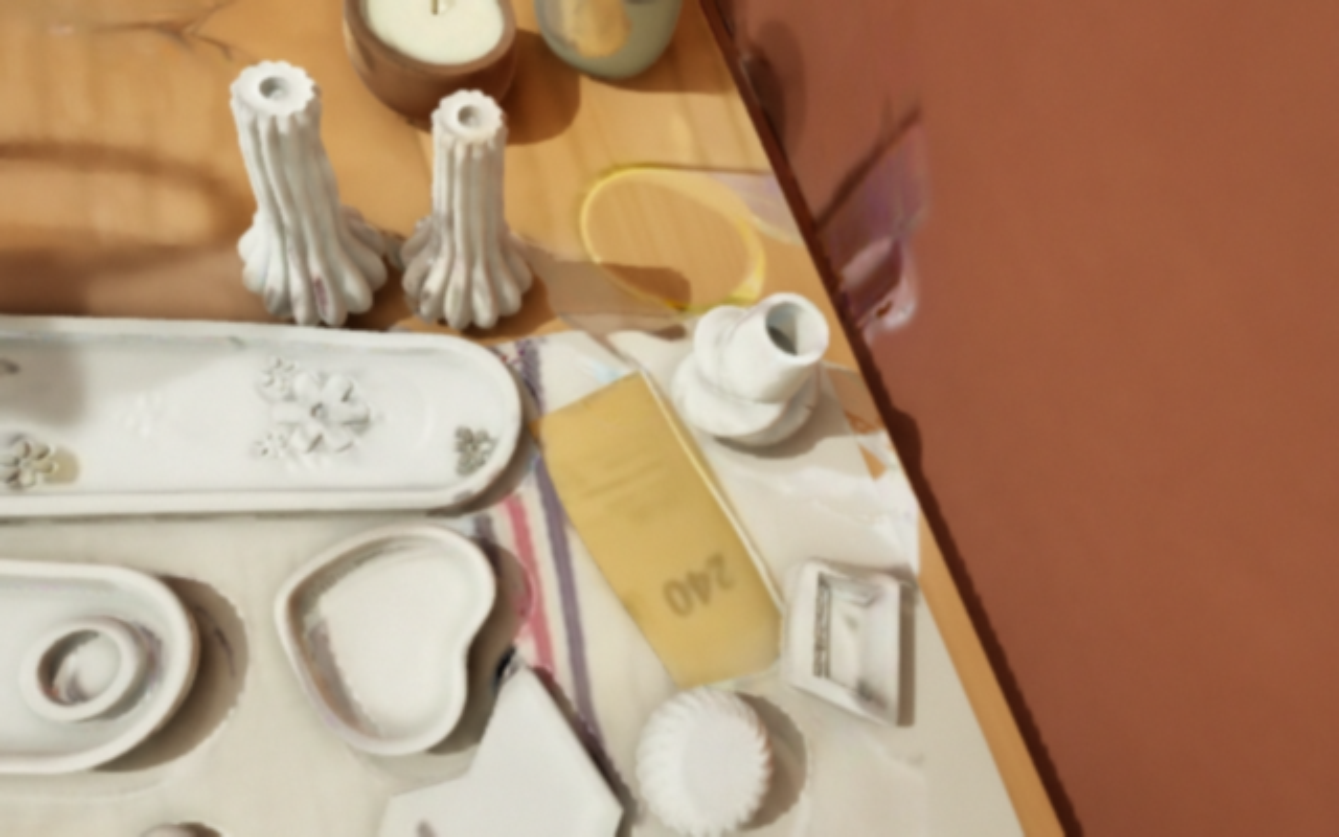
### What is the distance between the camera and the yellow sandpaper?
0.299 metres

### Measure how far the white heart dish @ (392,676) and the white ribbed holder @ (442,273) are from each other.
0.148 metres

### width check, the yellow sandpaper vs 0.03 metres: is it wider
Yes

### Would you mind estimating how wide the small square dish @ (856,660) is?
0.046 metres

